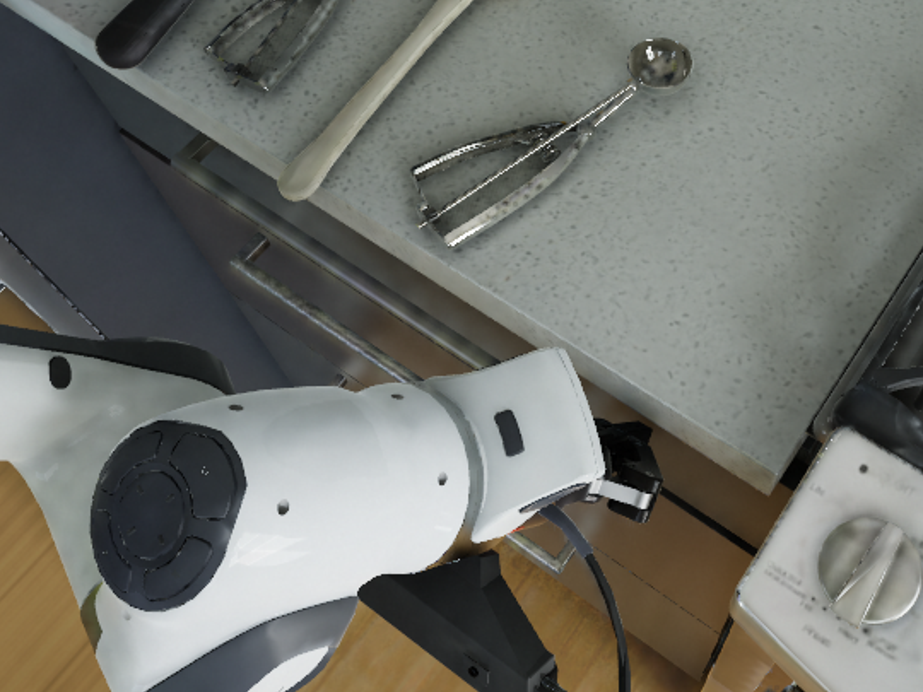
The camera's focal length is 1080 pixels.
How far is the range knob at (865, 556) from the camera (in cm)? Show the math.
True span ≈ 5.2 cm
Opposite edges: (853, 519), (887, 623)
Span in the image = sqrt((887 - 853)^2 + (623 - 519)^2) = 109 px
Distance = focal length * true span / span in the image = 1080 * 5.2 / 109 = 51.5 cm
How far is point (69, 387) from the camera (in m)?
0.44
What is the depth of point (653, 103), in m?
0.71
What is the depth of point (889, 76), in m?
0.72
